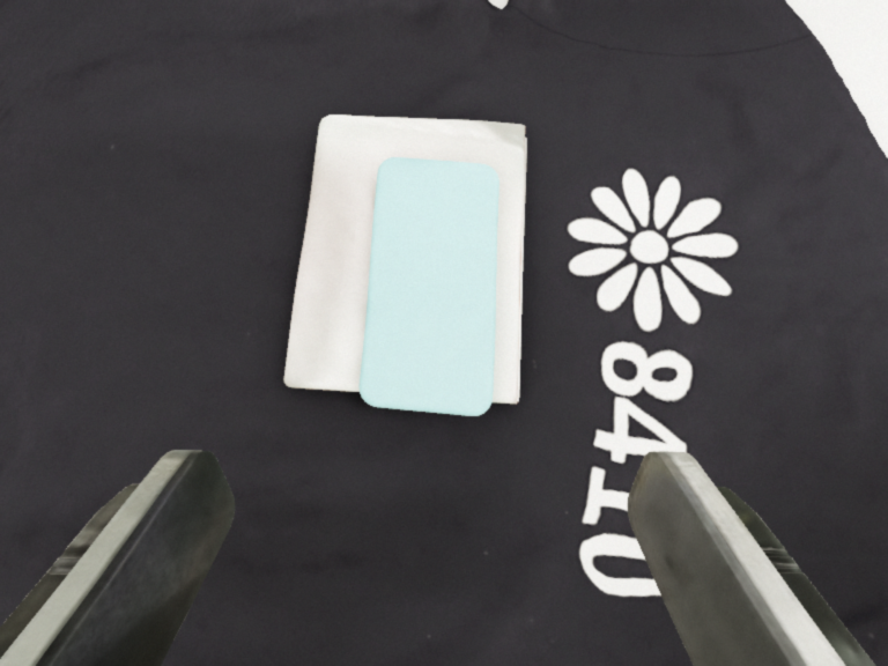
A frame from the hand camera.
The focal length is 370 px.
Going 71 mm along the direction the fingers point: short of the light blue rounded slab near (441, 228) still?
Yes

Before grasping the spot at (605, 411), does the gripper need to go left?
No

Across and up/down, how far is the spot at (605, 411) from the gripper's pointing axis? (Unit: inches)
right 4.0; down 3.7

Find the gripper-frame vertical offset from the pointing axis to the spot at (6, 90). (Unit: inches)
up 2.9

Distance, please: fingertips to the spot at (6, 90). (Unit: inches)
16.0

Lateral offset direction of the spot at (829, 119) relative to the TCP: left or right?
right

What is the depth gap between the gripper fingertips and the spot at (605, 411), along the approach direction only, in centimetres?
10.6

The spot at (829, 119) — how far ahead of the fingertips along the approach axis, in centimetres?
23.7

